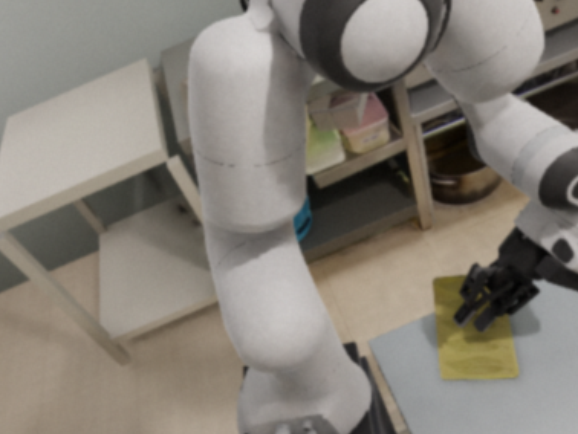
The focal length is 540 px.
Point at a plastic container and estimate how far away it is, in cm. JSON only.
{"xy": [360, 138], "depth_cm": 176.3}
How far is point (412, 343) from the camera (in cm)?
91.3
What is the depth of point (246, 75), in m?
0.432
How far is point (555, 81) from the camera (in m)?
1.853
